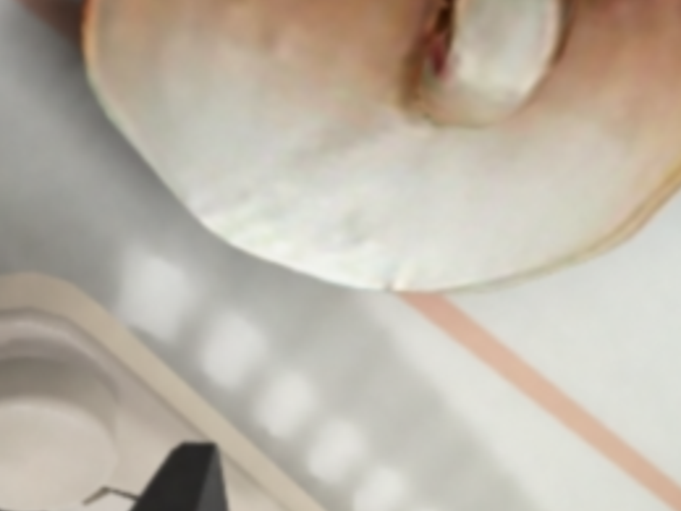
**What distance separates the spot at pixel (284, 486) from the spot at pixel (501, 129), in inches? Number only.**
2.1

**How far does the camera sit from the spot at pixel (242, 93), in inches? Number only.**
5.2

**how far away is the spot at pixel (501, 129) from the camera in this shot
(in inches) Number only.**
5.2

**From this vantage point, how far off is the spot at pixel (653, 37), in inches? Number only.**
5.2

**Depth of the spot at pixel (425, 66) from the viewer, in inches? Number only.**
4.9

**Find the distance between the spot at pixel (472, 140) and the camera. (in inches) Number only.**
5.2

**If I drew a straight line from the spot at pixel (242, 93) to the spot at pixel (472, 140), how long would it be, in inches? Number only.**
1.0

